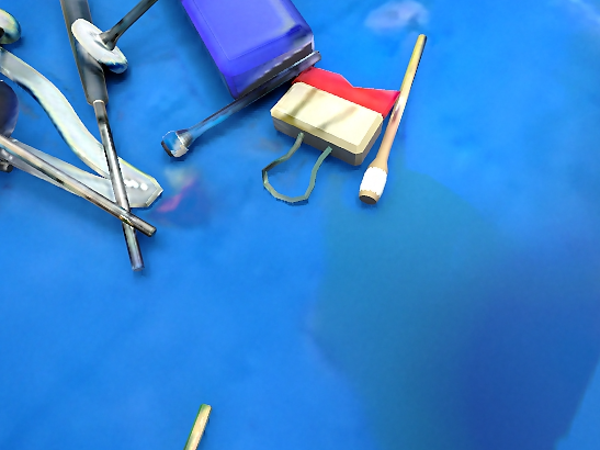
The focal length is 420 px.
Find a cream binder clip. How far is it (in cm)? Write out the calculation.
Pixel: (326, 113)
Edge pixels: (285, 200), (346, 81)
Apparent size = √((346 - 285)² + (200 - 81)²) = 134 px
Actual size ≈ 3.1 cm
Depth = focal length × actual size / apparent size = 420 × 3.1 / 134 = 9.7 cm
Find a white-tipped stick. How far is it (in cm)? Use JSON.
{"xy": [371, 192], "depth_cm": 8.5}
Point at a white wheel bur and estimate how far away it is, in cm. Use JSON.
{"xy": [98, 47], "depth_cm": 9.2}
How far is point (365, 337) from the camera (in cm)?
8.0
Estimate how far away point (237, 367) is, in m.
0.079
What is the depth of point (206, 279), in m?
0.085
